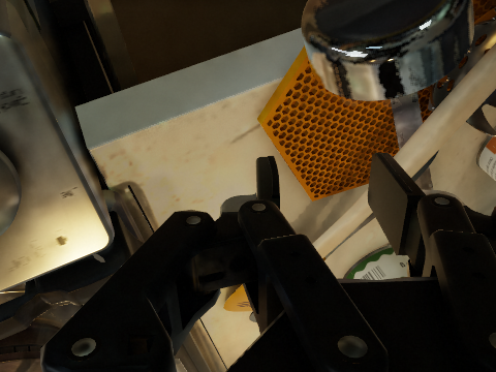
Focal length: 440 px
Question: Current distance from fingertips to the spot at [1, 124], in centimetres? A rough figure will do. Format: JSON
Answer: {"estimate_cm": 13}

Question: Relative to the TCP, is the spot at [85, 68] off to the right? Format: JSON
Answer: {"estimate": false}

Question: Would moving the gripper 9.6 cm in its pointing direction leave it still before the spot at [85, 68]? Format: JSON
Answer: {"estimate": true}

